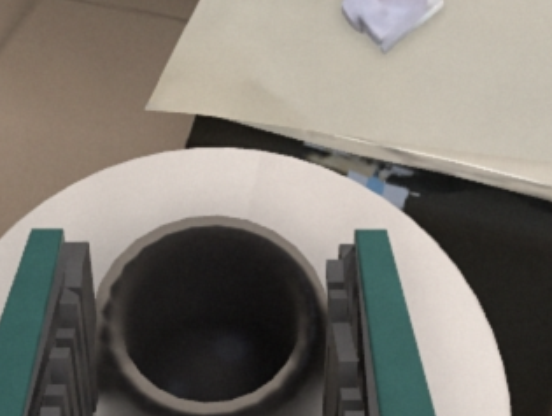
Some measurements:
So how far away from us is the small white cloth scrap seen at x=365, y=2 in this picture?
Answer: 35.3in
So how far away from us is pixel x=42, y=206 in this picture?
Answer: 6.7in
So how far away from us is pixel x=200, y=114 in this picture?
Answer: 35.6in
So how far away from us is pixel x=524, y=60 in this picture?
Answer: 33.7in
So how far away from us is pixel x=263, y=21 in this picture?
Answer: 36.1in
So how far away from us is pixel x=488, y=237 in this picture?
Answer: 33.2in
